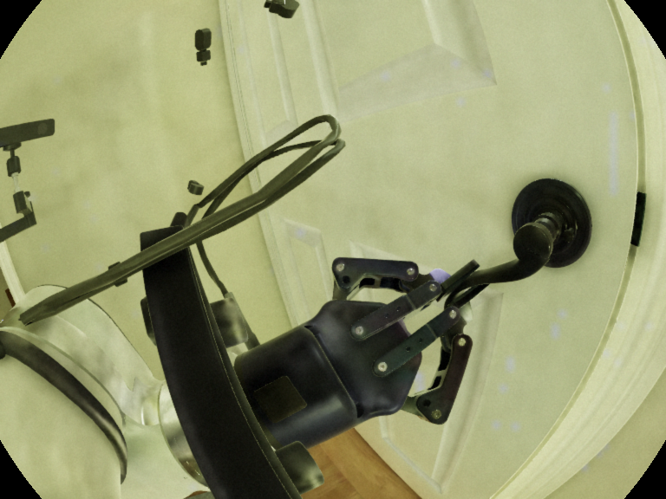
- camera proximity the spot at [281, 128] vs the spot at [200, 263]: The spot at [281, 128].
- camera proximity the spot at [287, 451] vs the spot at [191, 56]: The spot at [287, 451].
- farther target (the spot at [320, 202], the spot at [530, 87]): The spot at [320, 202].
- lens-to-spot at [336, 168] distance: 37.2 centimeters.
